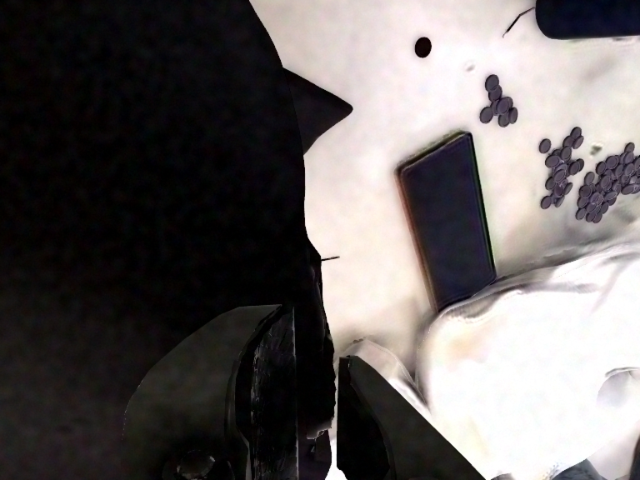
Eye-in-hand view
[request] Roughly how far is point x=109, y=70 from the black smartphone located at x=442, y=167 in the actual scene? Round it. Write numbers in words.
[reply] fourteen inches
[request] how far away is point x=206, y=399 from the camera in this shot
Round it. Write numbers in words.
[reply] three inches
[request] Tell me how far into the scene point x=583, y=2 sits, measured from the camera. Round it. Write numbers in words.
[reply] fifteen inches
